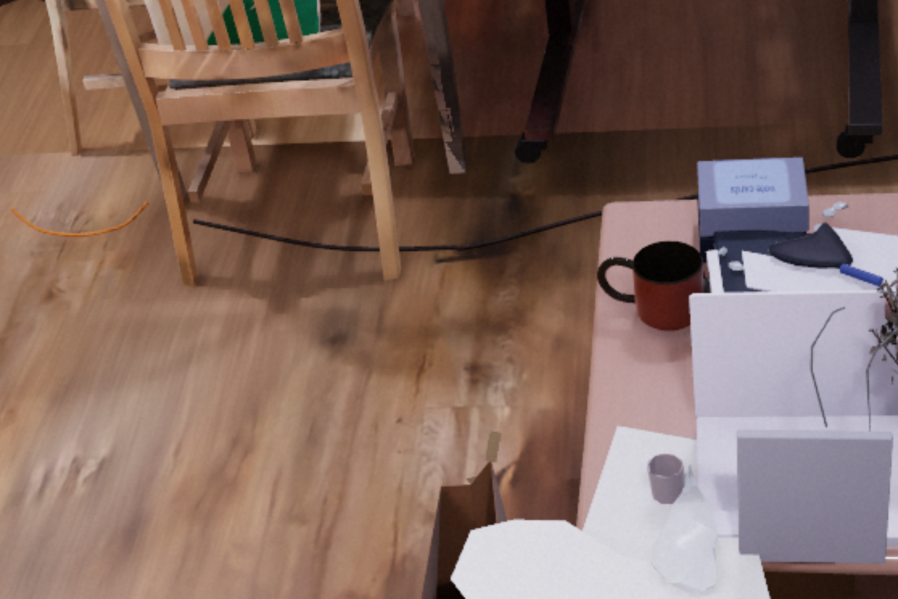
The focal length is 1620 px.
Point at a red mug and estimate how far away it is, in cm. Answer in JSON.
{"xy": [660, 266], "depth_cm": 237.7}
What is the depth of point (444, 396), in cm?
299.5
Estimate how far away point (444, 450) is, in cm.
288.7
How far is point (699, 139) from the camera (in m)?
3.469
